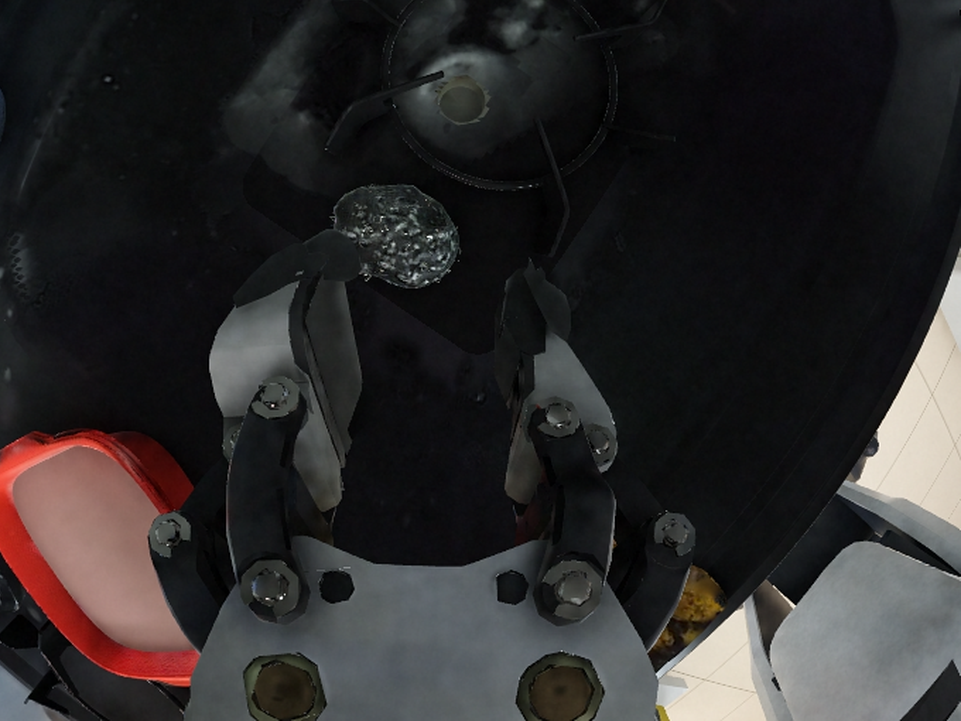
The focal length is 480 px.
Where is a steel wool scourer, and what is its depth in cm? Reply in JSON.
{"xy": [420, 241], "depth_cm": 23.0}
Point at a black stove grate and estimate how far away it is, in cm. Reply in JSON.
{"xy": [351, 118], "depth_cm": 23.2}
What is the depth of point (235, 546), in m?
0.061
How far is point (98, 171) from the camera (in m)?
0.213
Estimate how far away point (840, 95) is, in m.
0.171
